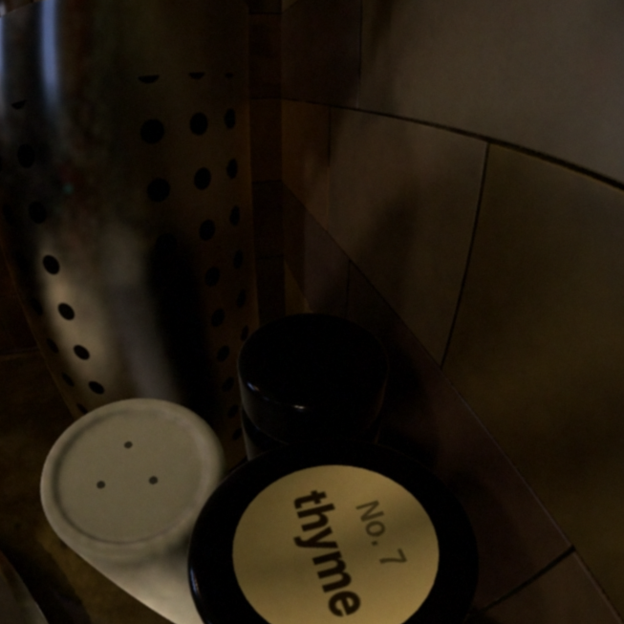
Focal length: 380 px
- Depth-wise, the black spice jar at (x=362, y=561) or the spot at pixel (x=377, y=93): which comes first?
= black spice jar at (x=362, y=561)
- Work out how far the white shaker at (x=128, y=449) is from the camera's viewpoint. (Unit: cm) Just the number.
= 6.4
- Depth estimate for the spot at pixel (x=379, y=105), please. (Unit: cm) Just the number.
= 8.5
- Depth of the spot at pixel (x=109, y=170) from the viewer, in cm? Just the number.
= 7.6
- How much deeper does the spot at pixel (x=100, y=379) sit in the image than the spot at pixel (x=445, y=377), in cm? Just the number.
= 2.8
- Calculate the distance from the black spice jar at (x=362, y=561) to the spot at pixel (x=458, y=311). (Unit: cm) Just the number.
= 4.9
- Distance from the white shaker at (x=128, y=449) to the spot at pixel (x=377, y=93), in cm? Just the number.
= 10.0
- Determine the distance from the spot at pixel (x=445, y=377) to the spot at pixel (x=379, y=105). (Unit: cm) Just the number.
= 6.8
